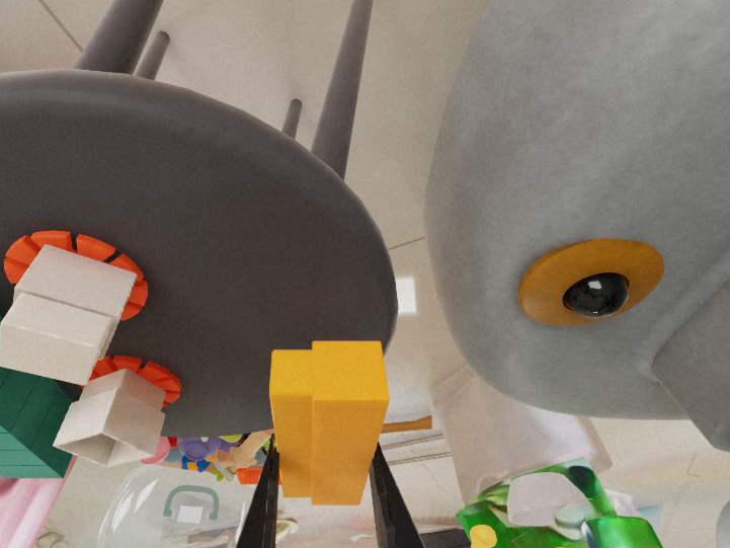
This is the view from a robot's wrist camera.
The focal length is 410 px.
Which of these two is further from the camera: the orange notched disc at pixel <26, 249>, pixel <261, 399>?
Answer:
pixel <261, 399>
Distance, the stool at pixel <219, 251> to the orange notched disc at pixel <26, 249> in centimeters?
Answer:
approx. 4.4 cm
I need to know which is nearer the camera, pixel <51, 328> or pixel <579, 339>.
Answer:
pixel <51, 328>
